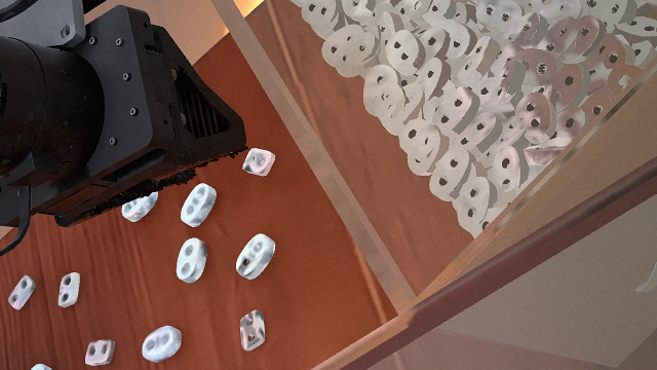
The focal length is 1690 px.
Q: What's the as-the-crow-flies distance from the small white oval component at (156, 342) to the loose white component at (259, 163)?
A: 10.1 cm
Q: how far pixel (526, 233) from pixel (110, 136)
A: 21.5 cm
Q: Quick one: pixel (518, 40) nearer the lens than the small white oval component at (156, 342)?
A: yes
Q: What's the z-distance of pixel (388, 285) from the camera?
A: 58.0 cm
